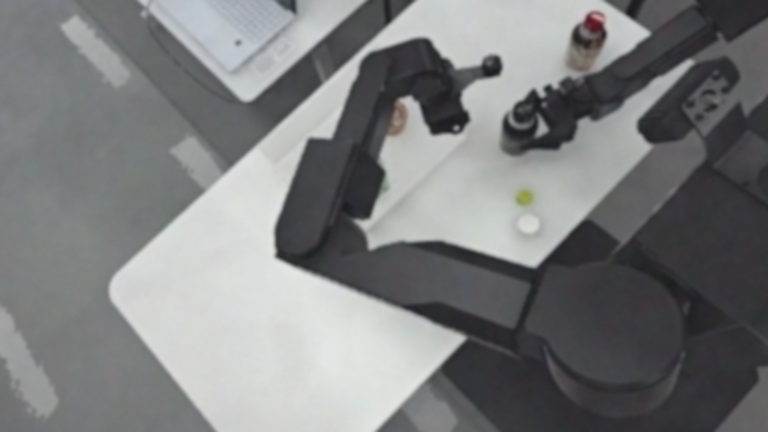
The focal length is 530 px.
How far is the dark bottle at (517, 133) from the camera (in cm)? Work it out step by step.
Physical size: about 6.4 cm
Edge pixels: (499, 129), (534, 137)
Size in the image = sqrt((534 - 499)^2 + (137 - 129)^2) = 36 px
Distance = focal length * physical size / size in the image = 530 * 6.4 / 36 = 94.2 cm
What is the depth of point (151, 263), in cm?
113.1
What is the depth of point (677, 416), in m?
1.32
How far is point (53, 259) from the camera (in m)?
2.06
